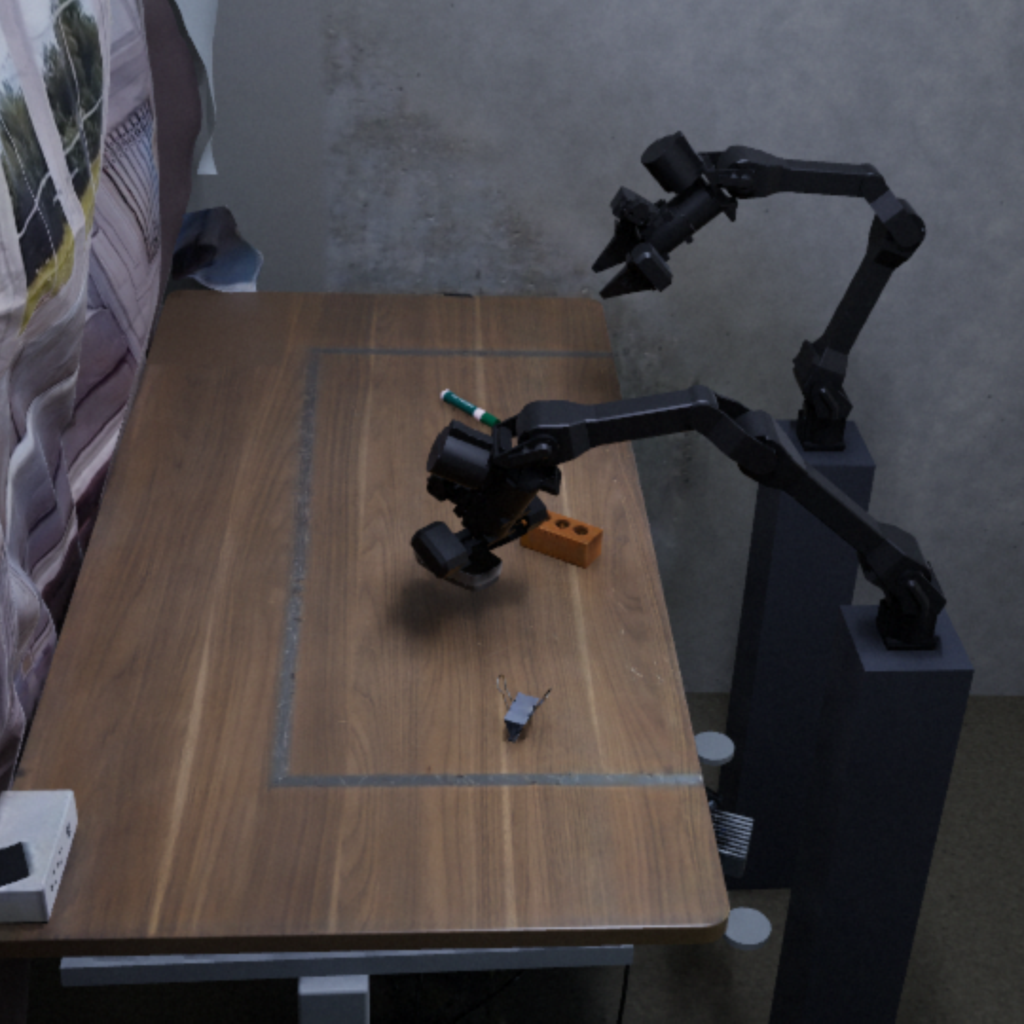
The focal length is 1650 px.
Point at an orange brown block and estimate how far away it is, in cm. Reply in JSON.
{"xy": [558, 545], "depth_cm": 217.3}
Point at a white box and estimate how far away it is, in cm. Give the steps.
Position in the image: (18, 827)
Endpoints: (1, 923), (40, 790)
Span in the image = sqrt((40 - 1)^2 + (923 - 790)^2) = 139 px
True span ≈ 14.3 cm
Distance from the camera = focal length * true span / span in the image = 1650 * 14.3 / 139 = 169.7 cm
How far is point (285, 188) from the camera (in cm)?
276.6
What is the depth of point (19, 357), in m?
1.86
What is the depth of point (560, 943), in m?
1.63
